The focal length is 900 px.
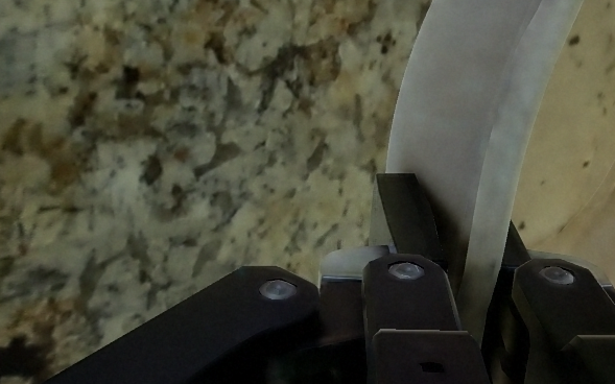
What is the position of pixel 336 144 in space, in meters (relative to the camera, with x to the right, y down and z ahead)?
(0.010, -0.017, 0.316)

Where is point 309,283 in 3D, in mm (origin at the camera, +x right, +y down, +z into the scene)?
(0, 12, 121)

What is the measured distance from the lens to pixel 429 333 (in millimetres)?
103

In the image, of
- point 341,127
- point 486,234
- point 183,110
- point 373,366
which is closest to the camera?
point 373,366

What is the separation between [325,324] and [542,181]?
13.7cm

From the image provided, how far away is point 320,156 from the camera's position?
1.024 ft

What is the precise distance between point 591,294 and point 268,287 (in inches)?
1.71

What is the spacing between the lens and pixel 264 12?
276 millimetres

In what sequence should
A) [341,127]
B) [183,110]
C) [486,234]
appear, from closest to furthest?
[486,234] < [183,110] < [341,127]

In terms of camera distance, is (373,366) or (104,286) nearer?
(373,366)

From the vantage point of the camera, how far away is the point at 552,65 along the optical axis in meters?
0.127

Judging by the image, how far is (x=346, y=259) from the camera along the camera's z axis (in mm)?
139

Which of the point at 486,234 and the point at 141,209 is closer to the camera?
the point at 486,234

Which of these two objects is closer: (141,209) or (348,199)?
(141,209)

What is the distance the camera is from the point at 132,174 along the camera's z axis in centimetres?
26.4

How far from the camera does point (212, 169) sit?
0.283 metres

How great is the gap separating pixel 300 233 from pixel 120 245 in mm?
72

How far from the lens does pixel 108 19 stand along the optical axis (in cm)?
24.2

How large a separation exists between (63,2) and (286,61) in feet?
0.263

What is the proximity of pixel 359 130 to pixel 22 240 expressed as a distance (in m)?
0.127

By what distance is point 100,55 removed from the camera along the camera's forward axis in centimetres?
24.4

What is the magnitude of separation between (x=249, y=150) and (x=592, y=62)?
0.110 m

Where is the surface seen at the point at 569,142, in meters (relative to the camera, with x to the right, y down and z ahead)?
(0.072, -0.014, 0.246)
